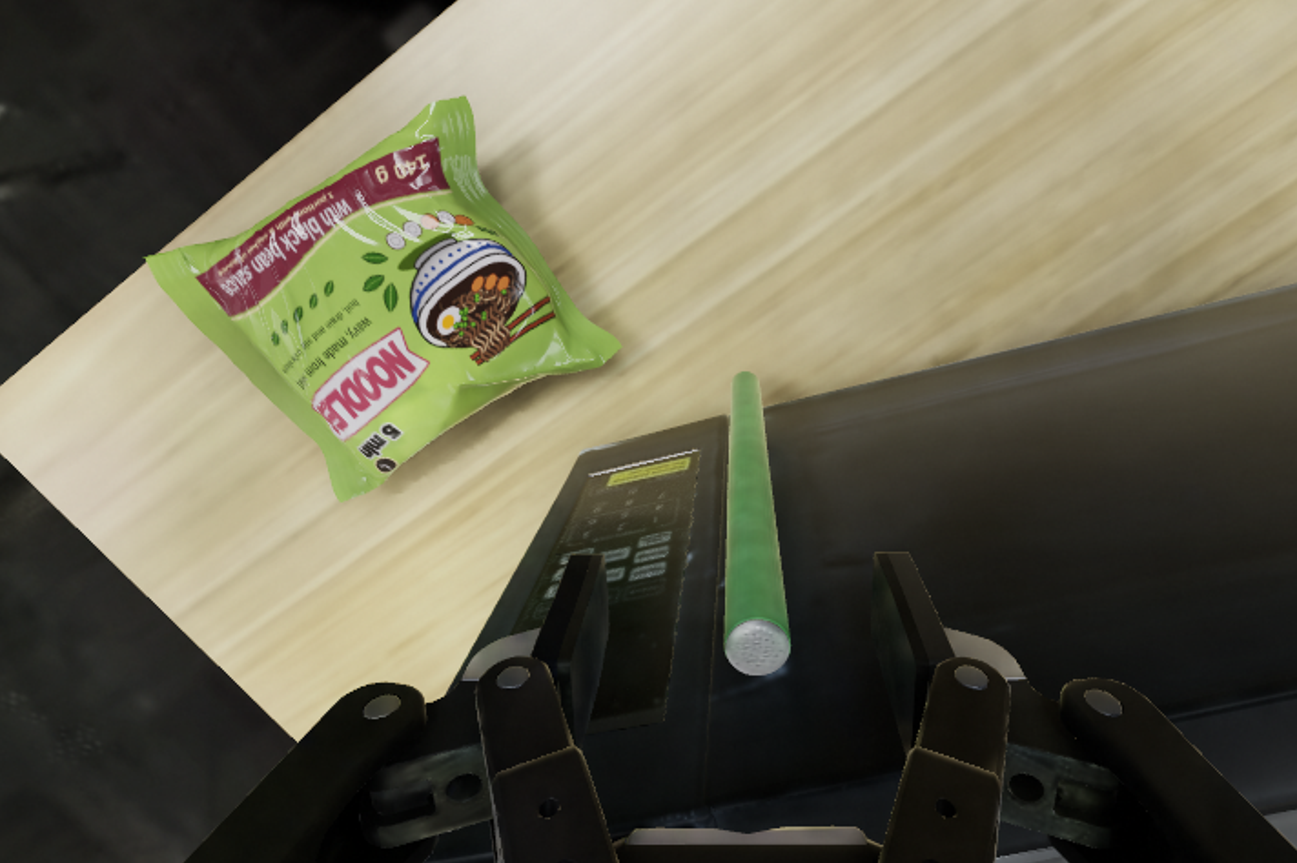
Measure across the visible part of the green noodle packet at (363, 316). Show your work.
True size ≈ 16.2 cm
Edges: (249, 378), (524, 229)
Size in pixels = √((524 − 249)² + (378 − 229)²) = 313 px
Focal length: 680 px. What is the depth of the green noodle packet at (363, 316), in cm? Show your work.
Depth = focal length × true size ÷ size in pixels = 680 × 16.2 ÷ 313 = 35.2 cm
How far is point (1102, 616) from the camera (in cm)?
16.6
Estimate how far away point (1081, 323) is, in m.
0.379
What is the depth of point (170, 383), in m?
0.388
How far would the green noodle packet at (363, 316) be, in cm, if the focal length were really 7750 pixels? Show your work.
Depth = focal length × true size ÷ size in pixels = 7750 × 16.2 ÷ 313 = 401.1 cm
